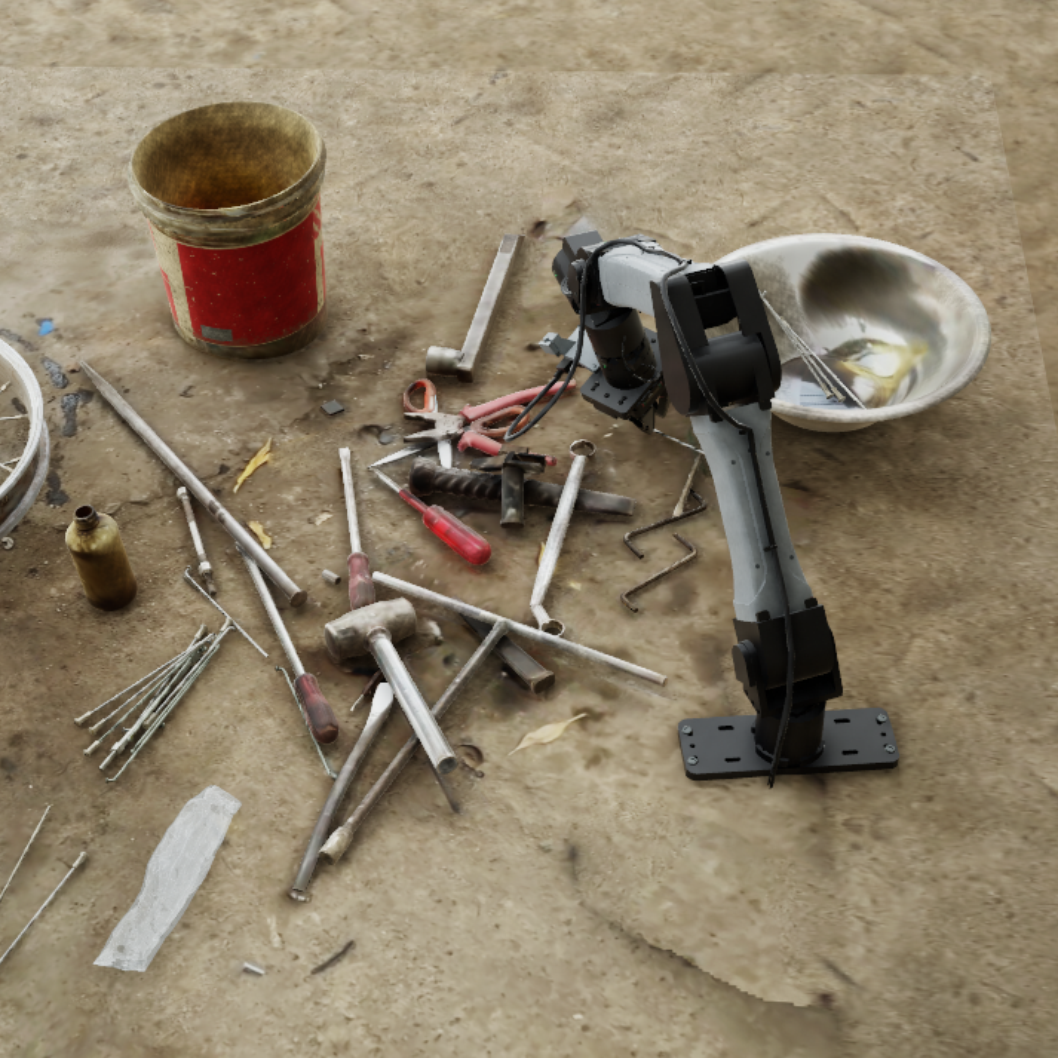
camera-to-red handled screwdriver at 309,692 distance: 2.25 m
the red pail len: 0.29 m
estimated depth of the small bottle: 2.36 m
